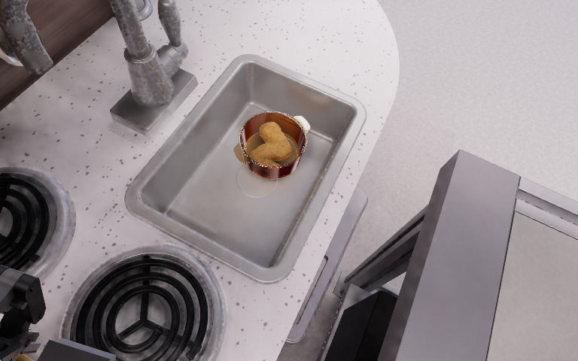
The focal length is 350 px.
Is the brown chicken drumstick at x=275, y=150 or is the tap lever at x=171, y=28 the farther one from the camera?
Answer:
The brown chicken drumstick.
Is point x=234, y=182 or is the tap spout at x=23, y=27 the farther one from the camera?
Answer:
Point x=234, y=182.
Is point x=446, y=249 or is point x=383, y=308 the farther one from the camera?
Answer:
Point x=383, y=308.
Is point x=53, y=125 or is point x=469, y=24 the farther one from the camera?
Answer:
Point x=469, y=24.
distance from the tap lever at x=171, y=28 to point x=425, y=96?
Answer:
About 102.0 cm.
For this image, determine the depth of point x=425, y=96.
Answer:
About 118.9 cm.
What is the distance between the camera and point x=396, y=37?
Answer:
About 131.2 cm.
How far from the tap spout at x=23, y=27 is the brown chicken drumstick at x=275, y=150?
Answer:
About 27.2 cm.
